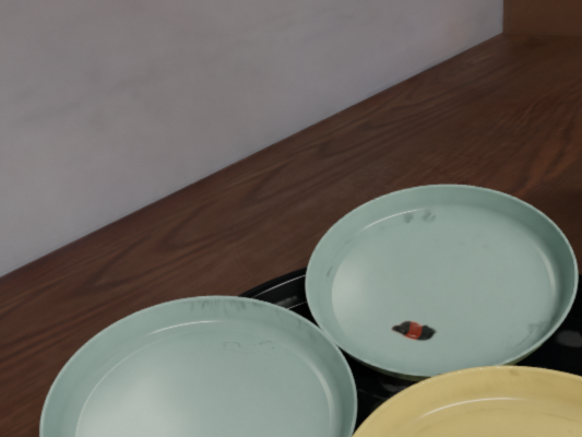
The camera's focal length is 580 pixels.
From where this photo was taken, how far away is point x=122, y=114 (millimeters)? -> 644 millimetres
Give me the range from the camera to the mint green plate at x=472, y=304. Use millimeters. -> 406 millimetres
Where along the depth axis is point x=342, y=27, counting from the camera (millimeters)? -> 829 millimetres
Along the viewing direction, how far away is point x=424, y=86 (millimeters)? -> 901 millimetres
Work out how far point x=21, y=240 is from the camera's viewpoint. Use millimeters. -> 603 millimetres
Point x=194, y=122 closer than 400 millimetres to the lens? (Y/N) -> N
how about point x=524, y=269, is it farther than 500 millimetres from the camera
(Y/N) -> N
